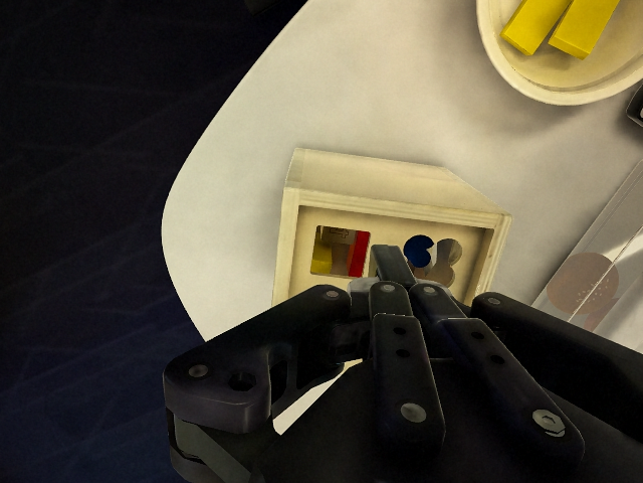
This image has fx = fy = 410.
To aim the arm at the yellow block seen at [584, 13], jog it 0.177 m to the right and 0.119 m up.
Relative to the end effector, the surface at [496, 256] falls on the right.
Measured from the fingertips, the surface at [547, 48] is 0.285 m away.
